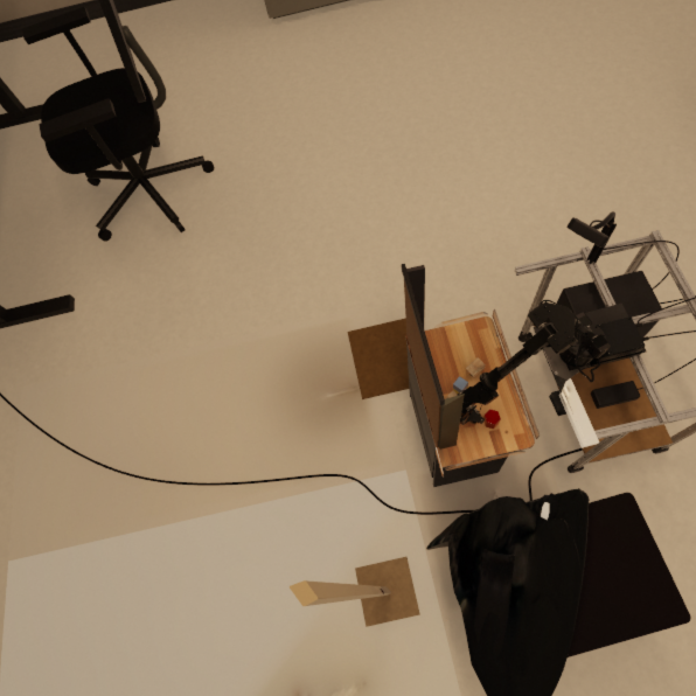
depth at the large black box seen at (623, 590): 1.21 metres
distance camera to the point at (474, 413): 1.32 metres
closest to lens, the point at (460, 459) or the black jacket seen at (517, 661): the black jacket seen at (517, 661)
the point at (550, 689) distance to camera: 1.15 metres
